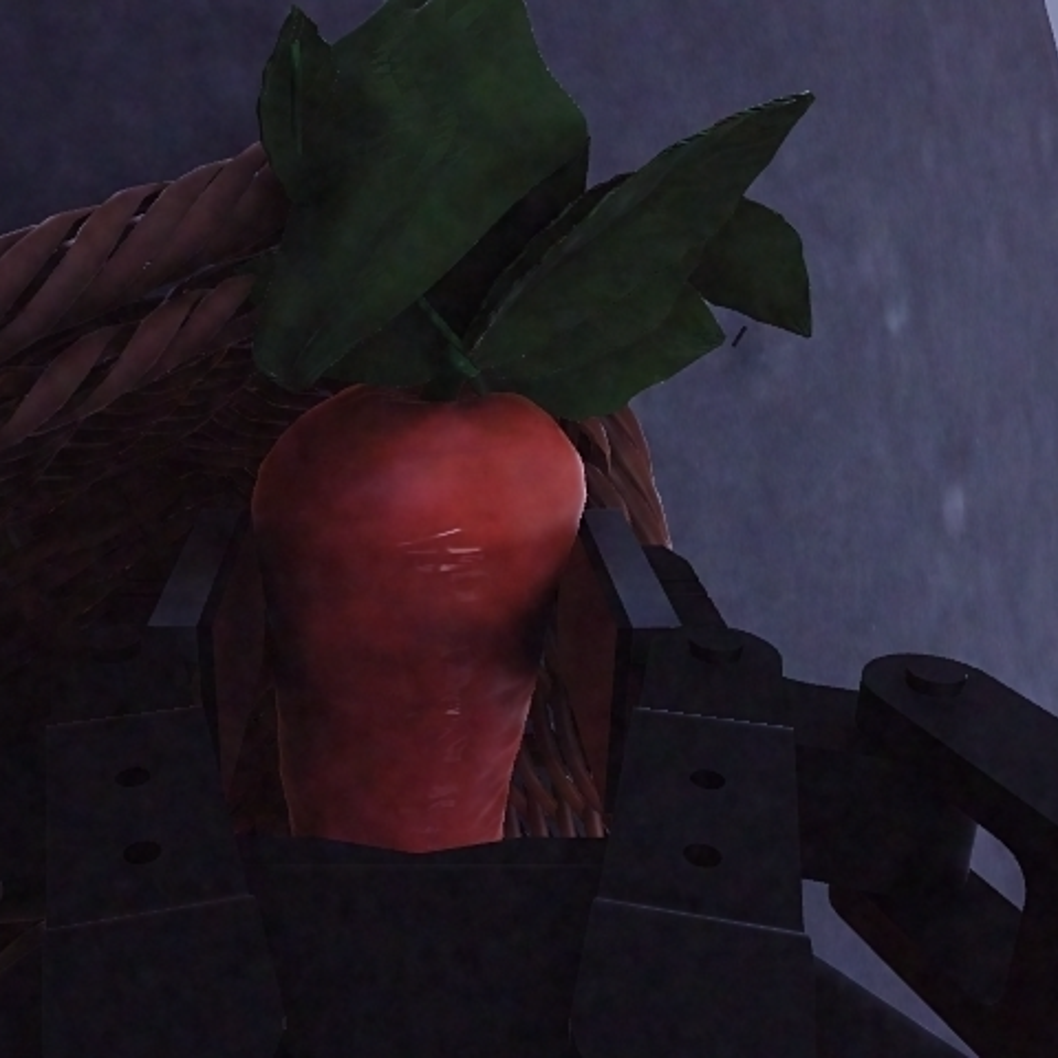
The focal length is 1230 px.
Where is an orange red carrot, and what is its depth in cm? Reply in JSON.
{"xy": [576, 305], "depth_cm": 13.5}
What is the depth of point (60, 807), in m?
0.08
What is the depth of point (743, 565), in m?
0.30
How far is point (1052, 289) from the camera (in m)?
0.45
